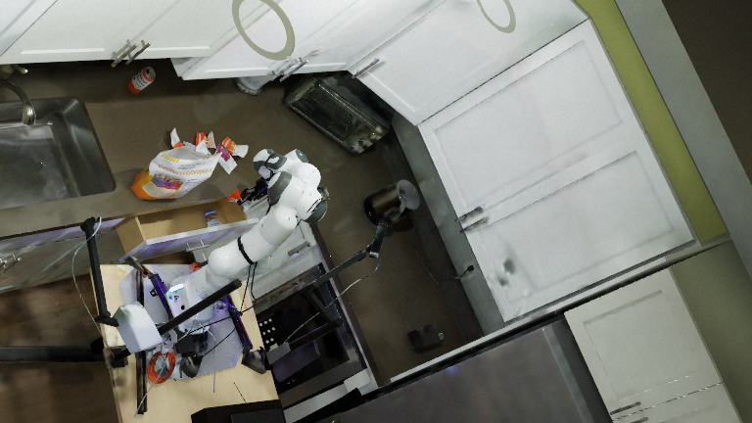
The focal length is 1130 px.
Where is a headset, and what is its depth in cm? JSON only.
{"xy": [143, 337], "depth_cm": 359.2}
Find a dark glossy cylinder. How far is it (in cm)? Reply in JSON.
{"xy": [399, 204], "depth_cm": 492.3}
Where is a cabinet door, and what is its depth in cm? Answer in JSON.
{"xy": [486, 145], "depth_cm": 462.4}
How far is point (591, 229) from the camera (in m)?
4.378
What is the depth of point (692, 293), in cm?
393.3
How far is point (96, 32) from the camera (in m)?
3.286
